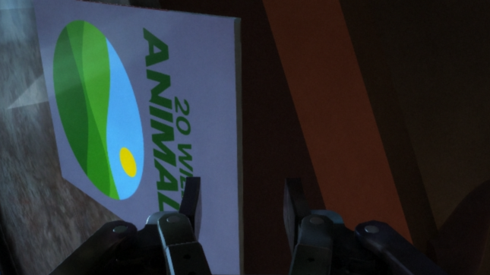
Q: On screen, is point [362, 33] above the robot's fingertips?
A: Yes
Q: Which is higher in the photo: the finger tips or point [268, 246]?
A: The finger tips
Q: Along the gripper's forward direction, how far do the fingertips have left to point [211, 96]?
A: About 0.031 m
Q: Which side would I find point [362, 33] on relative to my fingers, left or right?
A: Right
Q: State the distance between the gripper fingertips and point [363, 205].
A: About 0.234 m
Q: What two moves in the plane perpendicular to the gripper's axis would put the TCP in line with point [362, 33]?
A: 0.120 m right / 0.028 m up
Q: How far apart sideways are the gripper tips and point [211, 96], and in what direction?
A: 0.015 m left
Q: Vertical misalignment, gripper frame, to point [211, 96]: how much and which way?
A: 0.038 m up
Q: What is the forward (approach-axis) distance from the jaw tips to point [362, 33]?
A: About 0.273 m
